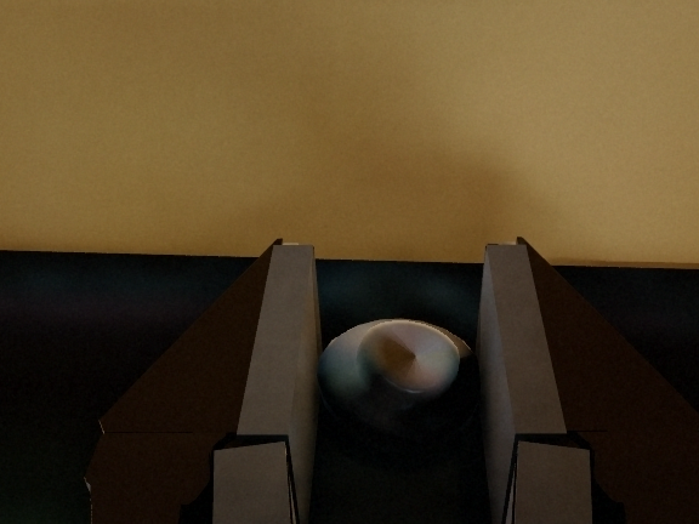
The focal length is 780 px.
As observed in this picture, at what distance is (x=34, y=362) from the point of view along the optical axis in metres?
0.14

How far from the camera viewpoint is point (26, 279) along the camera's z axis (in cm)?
15.0

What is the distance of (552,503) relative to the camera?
82 millimetres

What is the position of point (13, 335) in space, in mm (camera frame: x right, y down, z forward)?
(-59, 13, 140)

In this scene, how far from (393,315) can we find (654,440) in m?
0.06

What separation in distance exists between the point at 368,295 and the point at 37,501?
6.4 cm

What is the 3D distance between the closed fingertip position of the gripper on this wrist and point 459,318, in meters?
0.02

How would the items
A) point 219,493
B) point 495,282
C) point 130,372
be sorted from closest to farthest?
1. point 219,493
2. point 495,282
3. point 130,372

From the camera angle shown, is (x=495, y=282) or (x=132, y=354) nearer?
(x=495, y=282)

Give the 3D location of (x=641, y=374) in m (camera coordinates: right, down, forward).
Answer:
(0.037, 0.014, 0.096)

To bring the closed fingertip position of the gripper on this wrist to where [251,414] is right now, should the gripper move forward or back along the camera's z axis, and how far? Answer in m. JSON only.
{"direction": "back", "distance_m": 0.033}

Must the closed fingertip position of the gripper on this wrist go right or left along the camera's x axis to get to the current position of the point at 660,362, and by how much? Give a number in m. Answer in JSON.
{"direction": "right", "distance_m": 0.047}

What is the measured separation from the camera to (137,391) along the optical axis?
0.320ft

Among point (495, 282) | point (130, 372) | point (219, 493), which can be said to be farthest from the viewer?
point (130, 372)

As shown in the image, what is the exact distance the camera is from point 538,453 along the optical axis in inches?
3.43

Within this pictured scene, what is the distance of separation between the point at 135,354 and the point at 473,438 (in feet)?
0.20

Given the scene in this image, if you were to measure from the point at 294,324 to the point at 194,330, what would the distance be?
13mm

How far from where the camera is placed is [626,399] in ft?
0.31

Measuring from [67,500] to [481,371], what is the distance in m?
0.07

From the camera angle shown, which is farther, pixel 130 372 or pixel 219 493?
pixel 130 372

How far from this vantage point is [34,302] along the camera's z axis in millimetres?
145

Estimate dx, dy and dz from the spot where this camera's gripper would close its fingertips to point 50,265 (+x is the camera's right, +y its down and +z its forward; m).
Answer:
(-0.065, -0.008, 0.026)

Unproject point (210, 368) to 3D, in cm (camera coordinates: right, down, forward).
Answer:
(-1.8, 1.4, 10.0)

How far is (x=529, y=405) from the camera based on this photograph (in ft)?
0.30

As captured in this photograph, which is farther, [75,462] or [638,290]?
[638,290]

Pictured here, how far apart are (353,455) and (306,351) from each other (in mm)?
23

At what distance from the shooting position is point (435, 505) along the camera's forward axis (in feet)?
0.38
